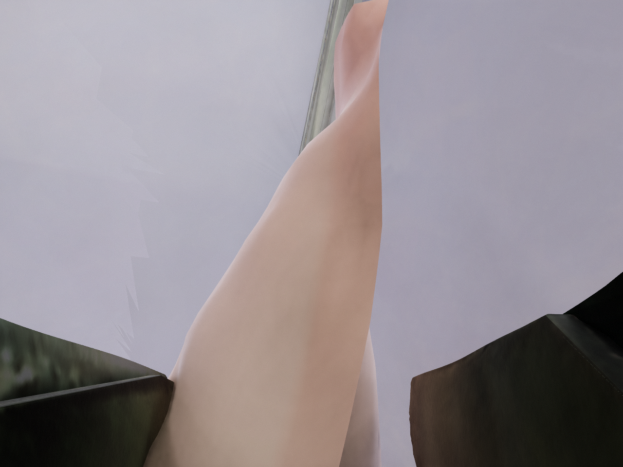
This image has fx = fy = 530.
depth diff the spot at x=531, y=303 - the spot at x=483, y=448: 31.2 cm
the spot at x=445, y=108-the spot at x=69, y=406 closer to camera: the spot at x=69, y=406
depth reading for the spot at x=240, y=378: 7.4 cm
